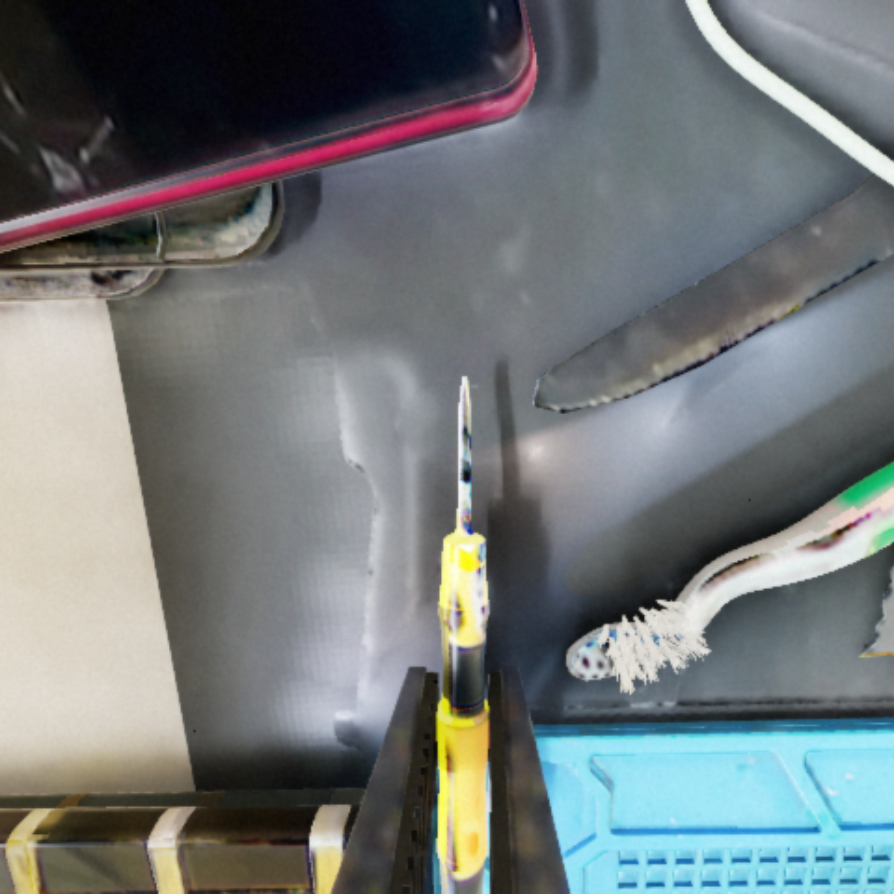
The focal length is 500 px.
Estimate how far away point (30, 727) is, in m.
0.138
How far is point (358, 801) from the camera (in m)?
0.131
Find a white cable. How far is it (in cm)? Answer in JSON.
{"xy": [773, 88], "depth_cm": 10.2}
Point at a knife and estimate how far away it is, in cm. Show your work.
Location: (772, 276)
Edge pixels: (715, 272), (752, 335)
Size in pixels = √((752 - 715)² + (335 - 272)²) = 73 px
Physical size ≈ 1.7 cm
Distance from the camera = focal length · physical size / size in pixels = 500 · 1.7 / 73 = 11.6 cm
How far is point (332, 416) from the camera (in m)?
0.120
